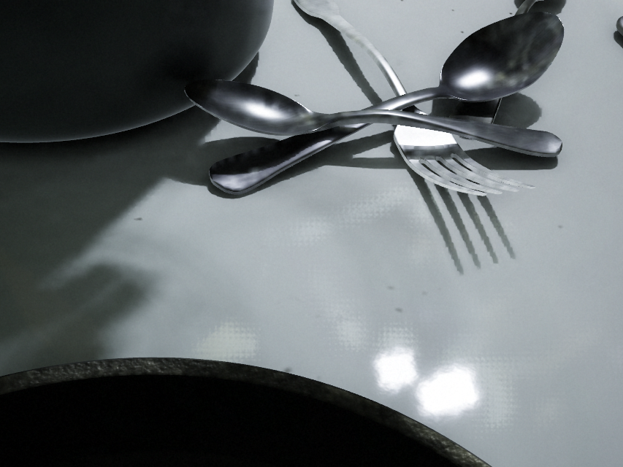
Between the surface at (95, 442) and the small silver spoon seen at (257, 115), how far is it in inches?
5.9
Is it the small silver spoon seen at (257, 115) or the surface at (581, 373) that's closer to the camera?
surface at (581, 373)
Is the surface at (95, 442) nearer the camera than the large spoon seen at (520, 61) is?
Yes
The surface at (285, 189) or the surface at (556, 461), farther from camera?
surface at (285, 189)
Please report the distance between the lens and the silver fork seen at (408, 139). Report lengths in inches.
12.3
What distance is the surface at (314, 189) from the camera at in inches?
11.6
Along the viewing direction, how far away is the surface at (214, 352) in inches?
9.4
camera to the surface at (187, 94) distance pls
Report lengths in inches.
11.5
